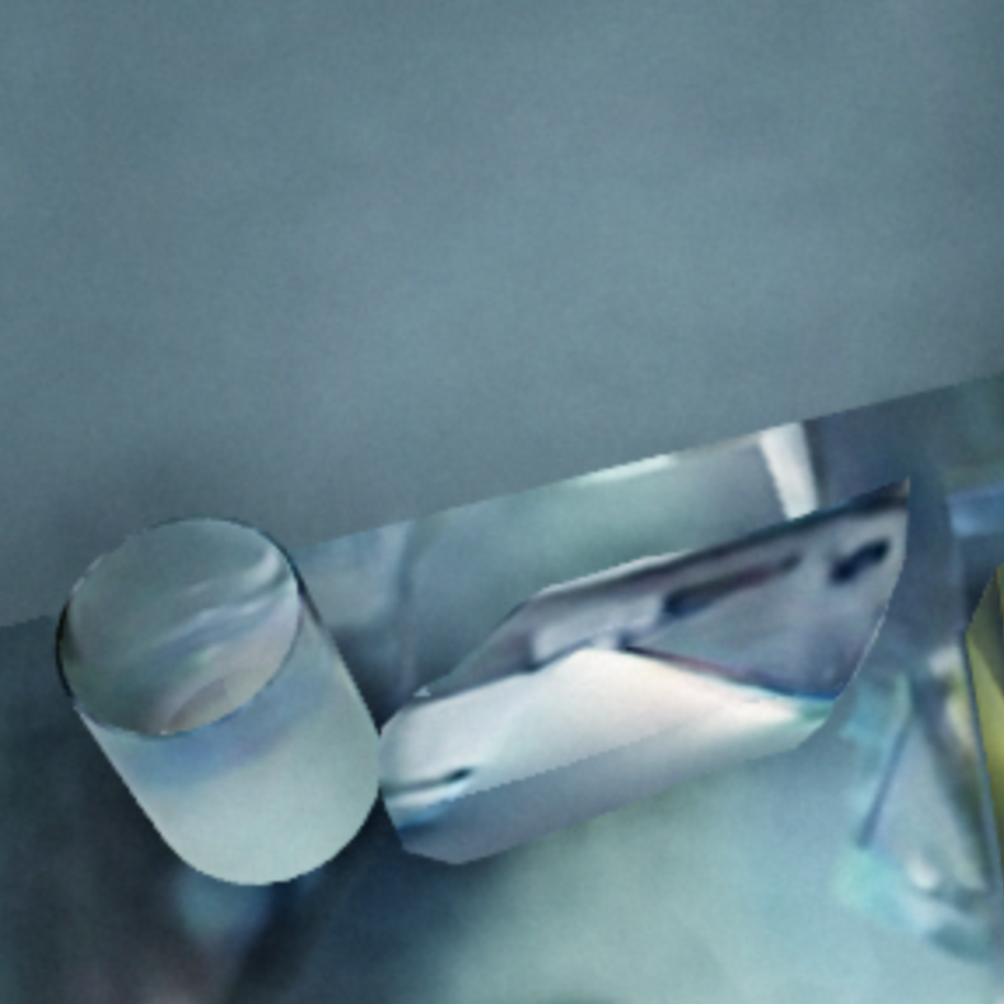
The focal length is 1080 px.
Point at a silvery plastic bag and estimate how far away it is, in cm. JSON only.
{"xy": [627, 641], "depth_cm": 20.2}
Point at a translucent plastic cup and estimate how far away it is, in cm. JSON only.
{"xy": [236, 792], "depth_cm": 18.7}
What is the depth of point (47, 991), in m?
0.20
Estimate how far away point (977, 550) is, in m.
0.28
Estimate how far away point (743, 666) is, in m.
0.21
